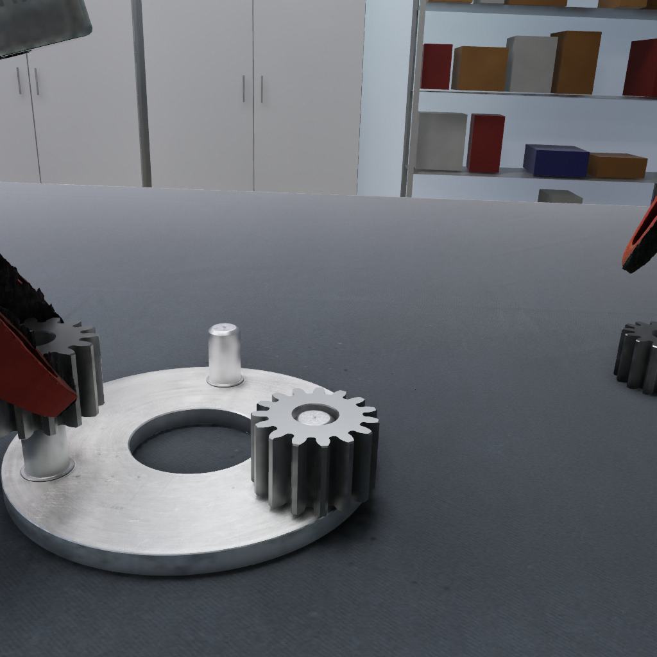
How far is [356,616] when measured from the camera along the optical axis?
188 mm

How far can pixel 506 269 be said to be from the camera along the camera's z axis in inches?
21.55

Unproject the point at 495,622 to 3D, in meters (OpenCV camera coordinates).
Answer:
(0.046, 0.081, 0.188)

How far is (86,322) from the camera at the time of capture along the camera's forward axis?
1.315ft

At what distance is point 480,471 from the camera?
26.0cm

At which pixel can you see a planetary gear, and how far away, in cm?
(304,453), 21.0 cm

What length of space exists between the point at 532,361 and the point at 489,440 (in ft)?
0.320

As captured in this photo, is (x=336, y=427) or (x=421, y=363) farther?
(x=421, y=363)

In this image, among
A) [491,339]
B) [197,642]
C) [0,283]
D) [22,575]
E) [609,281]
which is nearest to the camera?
[197,642]

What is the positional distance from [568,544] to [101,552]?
5.74 inches

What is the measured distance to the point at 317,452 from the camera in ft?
0.683

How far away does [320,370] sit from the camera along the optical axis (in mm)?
346

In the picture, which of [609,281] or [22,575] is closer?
[22,575]

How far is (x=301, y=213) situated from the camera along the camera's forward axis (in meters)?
0.743

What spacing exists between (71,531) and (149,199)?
25.18 inches

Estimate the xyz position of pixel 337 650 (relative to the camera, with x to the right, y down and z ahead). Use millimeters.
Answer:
(2, 83, 177)

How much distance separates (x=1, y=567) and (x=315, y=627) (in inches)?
3.76

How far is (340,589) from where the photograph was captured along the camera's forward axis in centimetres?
19.8
